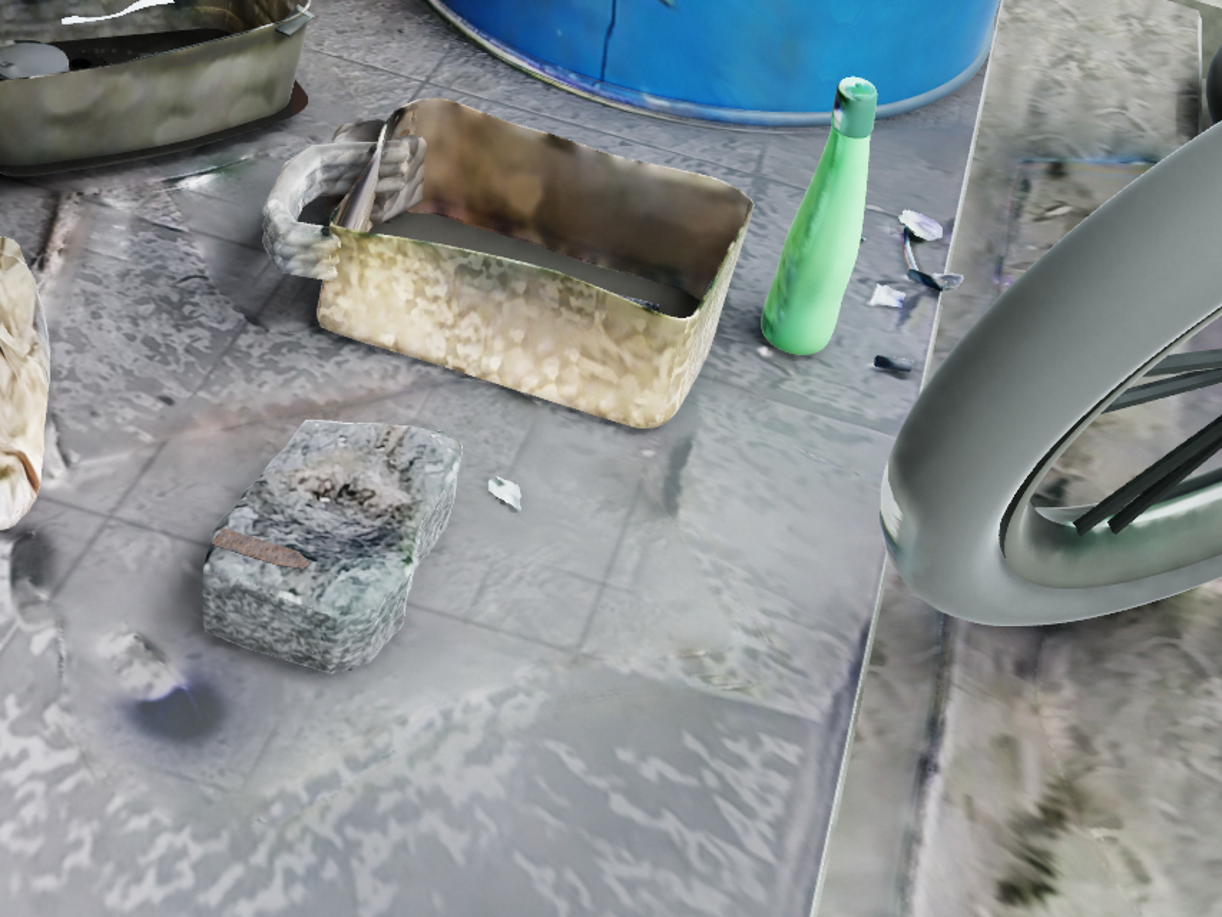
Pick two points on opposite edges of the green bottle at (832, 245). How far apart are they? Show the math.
Real span ≈ 5.3 cm
Edges: (788, 232), (857, 253)
Span in pixels = sqrt((857 - 788)^2 + (253 - 232)^2) = 72 px
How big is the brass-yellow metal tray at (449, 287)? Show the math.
Real span ≈ 32.5 cm
Edges: (276, 179), (719, 316)
Span in pixels = sqrt((719 - 276)^2 + (316 - 179)^2) = 464 px
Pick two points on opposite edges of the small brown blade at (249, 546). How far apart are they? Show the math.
Real span ≈ 5.4 cm
Edges: (216, 536), (307, 564)
Span in pixels = sqrt((307 - 216)^2 + (564 - 536)^2) = 95 px
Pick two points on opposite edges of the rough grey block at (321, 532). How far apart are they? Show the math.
Real span ≈ 11.1 cm
Edges: (235, 507), (419, 562)
Span in pixels = sqrt((419 - 235)^2 + (562 - 507)^2) = 192 px
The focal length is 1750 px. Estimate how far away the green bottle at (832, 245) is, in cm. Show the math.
Depth = focal length * real span / span in pixels = 1750 * 5.3 / 72 = 128.8 cm
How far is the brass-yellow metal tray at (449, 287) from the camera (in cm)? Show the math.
Depth = focal length * real span / span in pixels = 1750 * 32.5 / 464 = 122.6 cm
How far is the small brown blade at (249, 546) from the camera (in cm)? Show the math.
Depth = focal length * real span / span in pixels = 1750 * 5.4 / 95 = 99.5 cm
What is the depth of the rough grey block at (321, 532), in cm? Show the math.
Depth = focal length * real span / span in pixels = 1750 * 11.1 / 192 = 101.2 cm
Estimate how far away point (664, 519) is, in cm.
117.2
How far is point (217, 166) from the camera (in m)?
1.372
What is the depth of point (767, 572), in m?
1.154
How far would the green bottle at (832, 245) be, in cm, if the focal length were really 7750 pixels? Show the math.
Depth = focal length * real span / span in pixels = 7750 * 5.3 / 72 = 570.5 cm
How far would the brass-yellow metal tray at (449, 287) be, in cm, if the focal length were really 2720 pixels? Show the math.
Depth = focal length * real span / span in pixels = 2720 * 32.5 / 464 = 190.5 cm
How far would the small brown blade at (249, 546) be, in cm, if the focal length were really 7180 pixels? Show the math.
Depth = focal length * real span / span in pixels = 7180 * 5.4 / 95 = 408.1 cm
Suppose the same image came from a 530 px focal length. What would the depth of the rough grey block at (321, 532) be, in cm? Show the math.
Depth = focal length * real span / span in pixels = 530 * 11.1 / 192 = 30.6 cm
